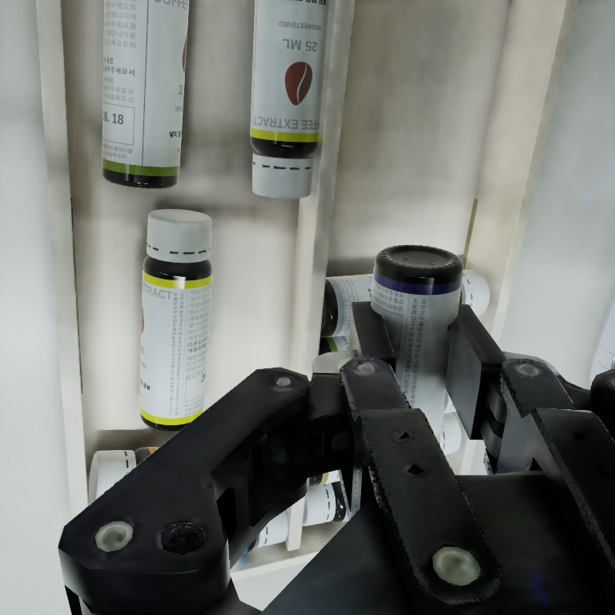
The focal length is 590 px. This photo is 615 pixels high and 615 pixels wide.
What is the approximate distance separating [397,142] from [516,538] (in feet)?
0.588

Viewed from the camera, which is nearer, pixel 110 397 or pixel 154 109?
pixel 154 109

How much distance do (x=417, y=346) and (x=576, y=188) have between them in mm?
178

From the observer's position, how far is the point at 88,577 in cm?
7.9

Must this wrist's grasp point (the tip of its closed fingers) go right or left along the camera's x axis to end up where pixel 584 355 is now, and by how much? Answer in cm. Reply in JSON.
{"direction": "right", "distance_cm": 12.7}

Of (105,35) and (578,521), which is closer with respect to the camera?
(578,521)

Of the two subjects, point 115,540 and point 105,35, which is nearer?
point 115,540

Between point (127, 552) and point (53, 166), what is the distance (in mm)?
122

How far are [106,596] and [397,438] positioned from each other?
4.9 cm

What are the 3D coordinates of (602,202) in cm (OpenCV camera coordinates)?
(14.7, -5.3, 29.5)

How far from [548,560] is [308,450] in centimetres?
5.4

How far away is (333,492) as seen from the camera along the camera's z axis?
264mm

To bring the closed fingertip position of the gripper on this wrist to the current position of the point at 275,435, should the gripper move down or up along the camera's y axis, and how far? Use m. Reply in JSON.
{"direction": "down", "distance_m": 0.018}

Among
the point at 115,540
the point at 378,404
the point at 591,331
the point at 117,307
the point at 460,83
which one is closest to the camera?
the point at 115,540

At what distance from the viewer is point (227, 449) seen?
0.332ft

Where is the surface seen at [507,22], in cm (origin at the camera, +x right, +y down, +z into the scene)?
(8.0, -11.4, 23.6)

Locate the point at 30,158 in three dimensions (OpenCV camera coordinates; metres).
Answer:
(-0.088, -0.048, 0.188)

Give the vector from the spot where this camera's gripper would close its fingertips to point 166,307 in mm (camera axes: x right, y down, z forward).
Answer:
(-76, -8, 24)

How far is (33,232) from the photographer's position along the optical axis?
0.644 feet

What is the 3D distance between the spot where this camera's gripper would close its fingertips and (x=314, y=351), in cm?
6.0

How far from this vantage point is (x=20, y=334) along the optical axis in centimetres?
20.6

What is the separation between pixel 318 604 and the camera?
77 millimetres

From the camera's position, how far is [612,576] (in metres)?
0.074

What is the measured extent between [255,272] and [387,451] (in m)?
0.146

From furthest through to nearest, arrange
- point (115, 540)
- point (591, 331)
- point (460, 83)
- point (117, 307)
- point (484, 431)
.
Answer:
1. point (591, 331)
2. point (460, 83)
3. point (117, 307)
4. point (484, 431)
5. point (115, 540)

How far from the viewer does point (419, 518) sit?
80 mm

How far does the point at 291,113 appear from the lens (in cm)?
19.0
